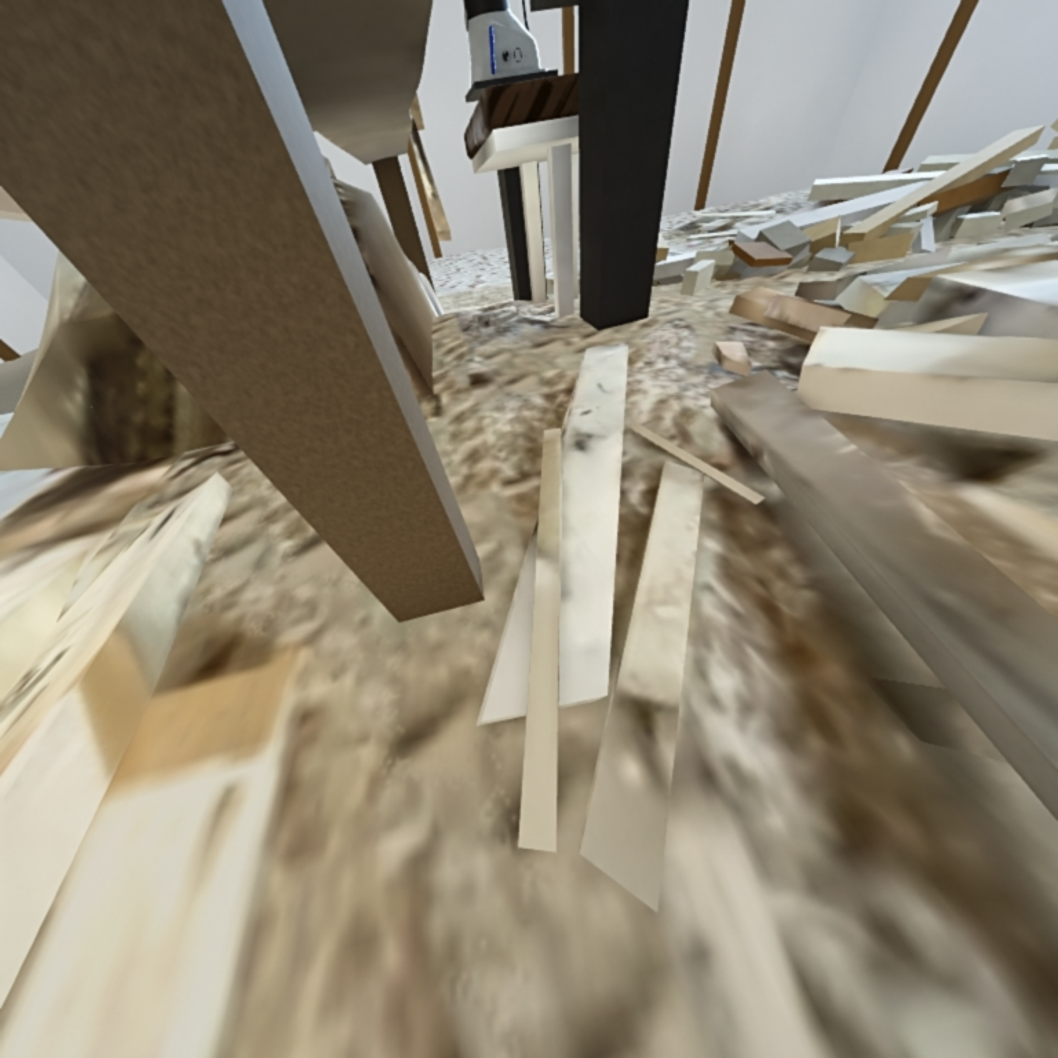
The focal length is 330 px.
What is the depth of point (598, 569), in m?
0.27
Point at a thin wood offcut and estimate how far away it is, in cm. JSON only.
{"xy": [550, 511], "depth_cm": 31.0}
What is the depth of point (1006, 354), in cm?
29.5
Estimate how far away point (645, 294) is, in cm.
67.3
